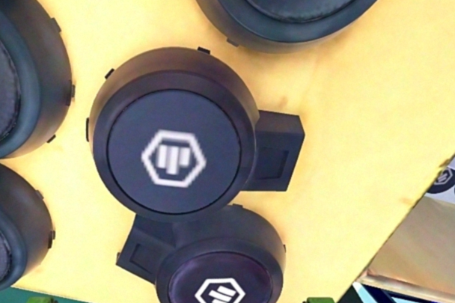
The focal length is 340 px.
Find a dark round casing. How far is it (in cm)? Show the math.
Position in the image: (244, 285)
Edge pixels: (169, 288), (270, 288)
Apparent size = 270 - 169 = 101 px
Actual size ≈ 6.3 cm
Depth = focal length × actual size / apparent size = 340 × 6.3 / 101 = 21.2 cm
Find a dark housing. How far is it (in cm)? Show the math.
Position in the image: (263, 133)
Edge pixels: (93, 160), (257, 107)
Apparent size = √((257 - 93)² + (160 - 107)²) = 172 px
Actual size ≈ 8.6 cm
Depth = focal length × actual size / apparent size = 340 × 8.6 / 172 = 17.0 cm
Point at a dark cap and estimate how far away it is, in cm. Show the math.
Position in the image: (181, 164)
Edge pixels: (116, 122), (231, 180)
Apparent size = √((231 - 116)² + (180 - 122)²) = 129 px
Actual size ≈ 6.3 cm
Depth = focal length × actual size / apparent size = 340 × 6.3 / 129 = 16.6 cm
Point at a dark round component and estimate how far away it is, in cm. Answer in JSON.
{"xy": [1, 63], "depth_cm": 14.5}
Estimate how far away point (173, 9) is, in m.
0.161
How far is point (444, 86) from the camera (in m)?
0.180
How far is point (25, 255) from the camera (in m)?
0.202
